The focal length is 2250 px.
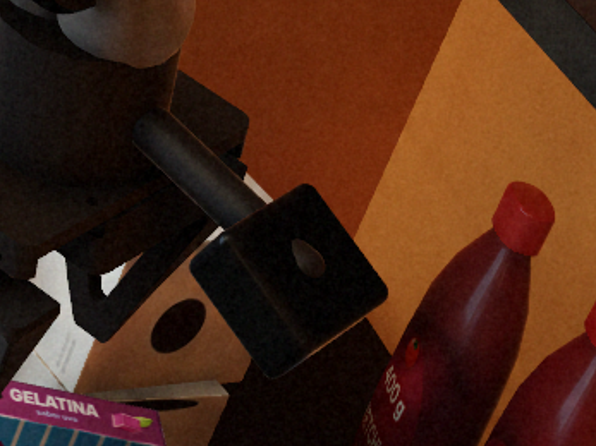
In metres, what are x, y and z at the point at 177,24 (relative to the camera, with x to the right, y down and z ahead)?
(-0.033, -0.055, 0.624)

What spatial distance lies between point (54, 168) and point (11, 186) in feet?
0.044

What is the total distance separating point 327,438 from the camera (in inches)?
44.01

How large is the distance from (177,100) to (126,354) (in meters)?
0.246

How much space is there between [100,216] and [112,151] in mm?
19

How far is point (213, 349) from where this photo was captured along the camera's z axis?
3.141ft

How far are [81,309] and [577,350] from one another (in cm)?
29.4

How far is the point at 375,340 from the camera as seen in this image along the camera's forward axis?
4.005 feet

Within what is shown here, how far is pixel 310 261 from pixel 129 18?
87 mm

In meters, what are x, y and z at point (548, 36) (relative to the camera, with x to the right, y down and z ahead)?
(0.068, -0.051, 0.616)

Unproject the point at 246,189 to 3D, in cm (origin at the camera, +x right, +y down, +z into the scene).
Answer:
(-1.5, -1.0, 64.1)

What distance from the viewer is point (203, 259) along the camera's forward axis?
630mm

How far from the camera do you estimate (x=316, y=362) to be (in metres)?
1.177

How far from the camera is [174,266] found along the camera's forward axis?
727 mm

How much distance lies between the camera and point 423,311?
1.056 m

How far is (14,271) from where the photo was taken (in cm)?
63.7

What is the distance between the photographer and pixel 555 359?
3.237ft
